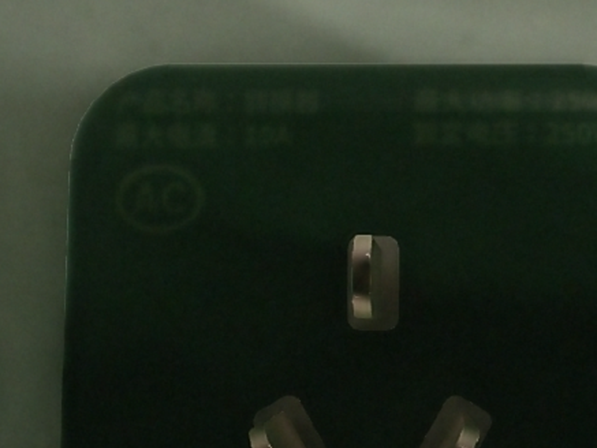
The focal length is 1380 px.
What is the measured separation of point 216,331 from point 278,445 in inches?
0.74

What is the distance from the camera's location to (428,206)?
12.3 cm

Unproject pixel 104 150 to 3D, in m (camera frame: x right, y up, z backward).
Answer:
(-0.017, 0.007, -0.127)

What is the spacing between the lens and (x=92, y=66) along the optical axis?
18.7cm

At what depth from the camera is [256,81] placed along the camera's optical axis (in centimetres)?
12.7

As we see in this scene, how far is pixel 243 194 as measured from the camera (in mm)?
125

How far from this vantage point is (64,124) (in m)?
0.19

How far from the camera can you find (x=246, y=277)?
4.90 inches

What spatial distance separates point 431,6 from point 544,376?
7.6cm

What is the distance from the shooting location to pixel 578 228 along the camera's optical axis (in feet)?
0.40

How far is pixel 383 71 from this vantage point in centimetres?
12.7

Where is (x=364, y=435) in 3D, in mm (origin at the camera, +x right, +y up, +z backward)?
(6, -19, -123)

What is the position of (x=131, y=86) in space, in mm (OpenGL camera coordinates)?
(-15, 13, -128)

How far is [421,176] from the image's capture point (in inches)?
4.87
